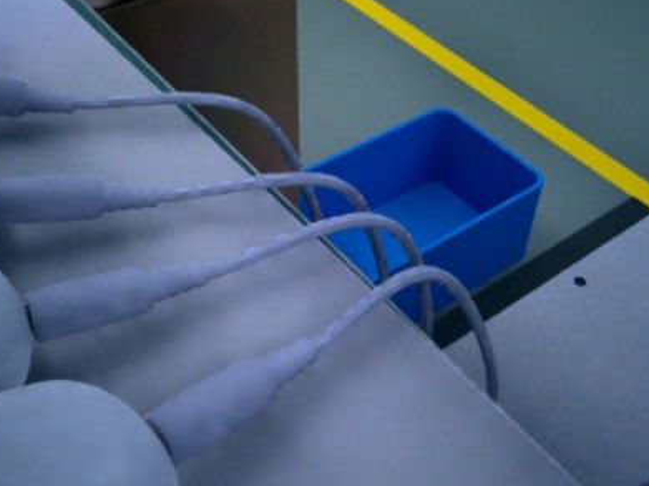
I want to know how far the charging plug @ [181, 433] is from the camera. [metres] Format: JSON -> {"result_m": 0.142}
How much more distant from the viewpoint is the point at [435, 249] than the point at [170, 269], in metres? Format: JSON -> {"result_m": 0.849}
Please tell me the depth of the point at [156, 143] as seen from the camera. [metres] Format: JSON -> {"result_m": 0.223}
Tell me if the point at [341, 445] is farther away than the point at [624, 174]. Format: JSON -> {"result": false}
